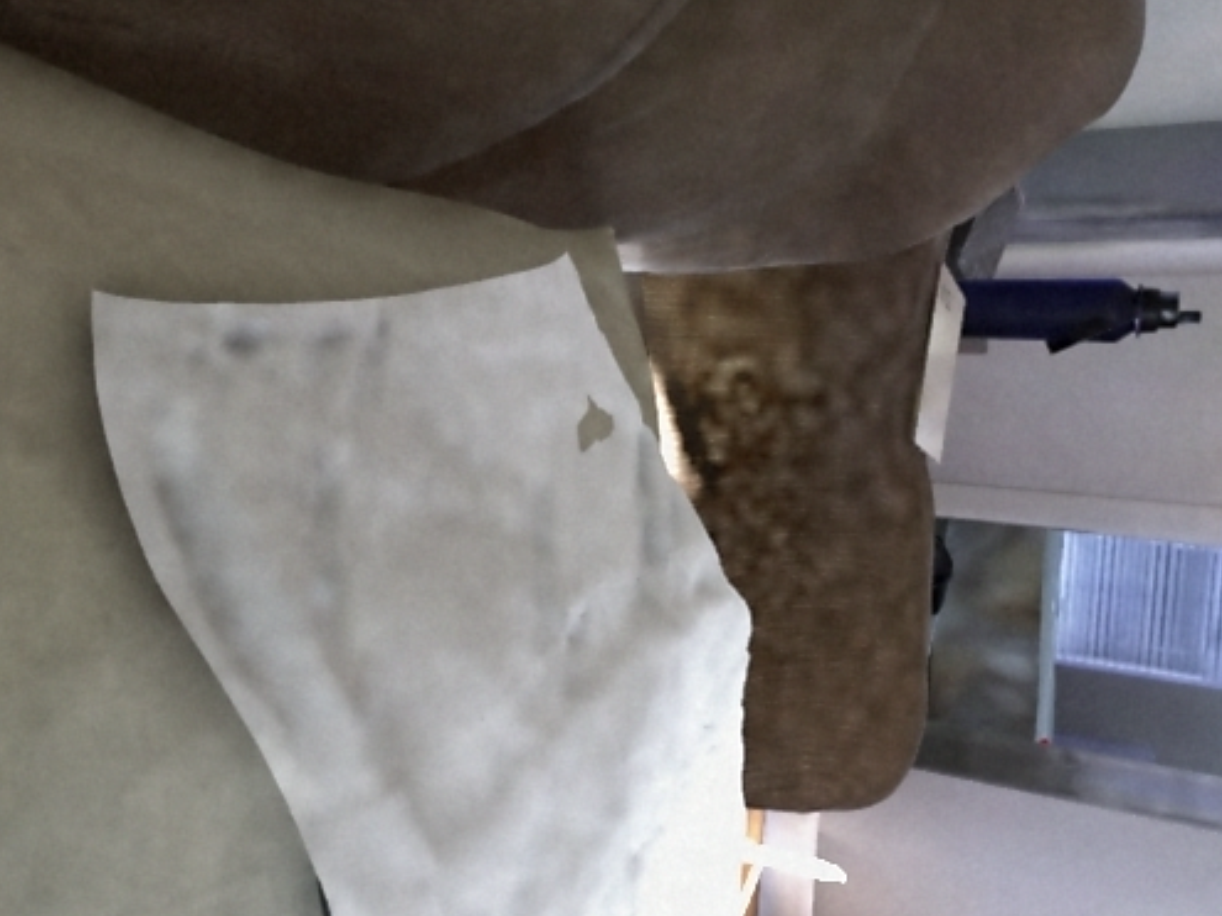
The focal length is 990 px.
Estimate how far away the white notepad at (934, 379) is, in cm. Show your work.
Physical size ≈ 19.3 cm
Opposite edges: (923, 454), (951, 276)
Size in the image = sqrt((951 - 923)^2 + (454 - 276)^2) = 180 px
Distance = focal length * physical size / size in the image = 990 * 19.3 / 180 = 106.2 cm
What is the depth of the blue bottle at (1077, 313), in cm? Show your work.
Physical size ≈ 9.0 cm
Opposite edges: (1077, 279), (1078, 345)
Size in the image = sqrt((1078 - 1077)^2 + (345 - 279)^2) = 66 px
Distance = focal length * physical size / size in the image = 990 * 9.0 / 66 = 135.0 cm
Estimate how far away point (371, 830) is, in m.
0.189
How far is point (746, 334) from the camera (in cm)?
96.8
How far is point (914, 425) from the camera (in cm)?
99.0
